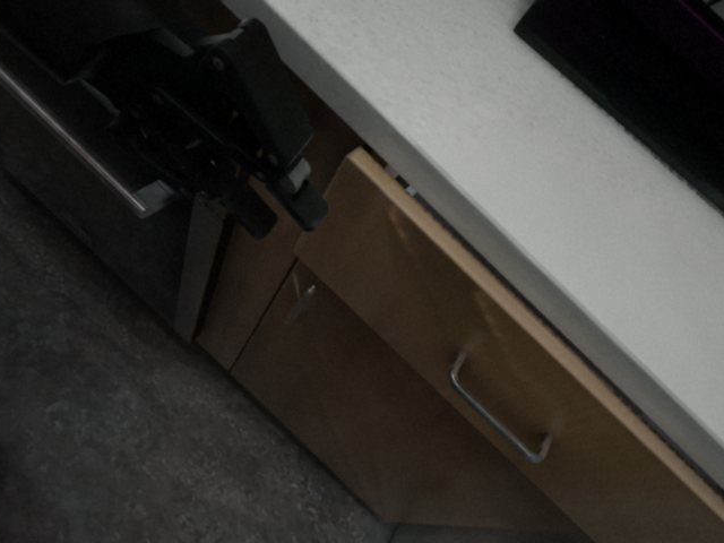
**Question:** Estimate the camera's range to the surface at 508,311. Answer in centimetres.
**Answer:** 31.3cm

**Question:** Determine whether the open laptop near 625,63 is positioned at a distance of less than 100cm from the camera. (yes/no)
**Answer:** Yes

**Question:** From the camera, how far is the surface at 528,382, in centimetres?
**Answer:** 34.5cm

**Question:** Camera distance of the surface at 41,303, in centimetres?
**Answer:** 95.3cm

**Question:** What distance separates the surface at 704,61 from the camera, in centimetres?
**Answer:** 47.5cm

